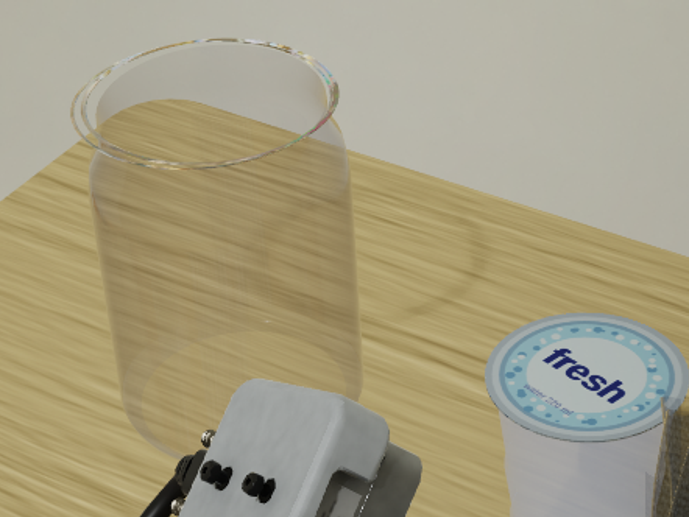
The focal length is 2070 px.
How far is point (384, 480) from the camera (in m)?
0.438
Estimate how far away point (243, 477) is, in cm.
44.8
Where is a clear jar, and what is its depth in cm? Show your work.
Pixel: (250, 262)
Edge pixels: (100, 265), (353, 220)
Span in the image = sqrt((353 - 100)^2 + (265 - 220)^2) = 257 px
Physical span ≈ 10.1 cm
Depth = focal length * physical span / span in the image = 2070 * 10.1 / 257 = 81.4 cm
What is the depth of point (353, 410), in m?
0.431
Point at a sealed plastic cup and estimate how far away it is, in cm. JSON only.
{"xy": [590, 500], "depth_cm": 72.8}
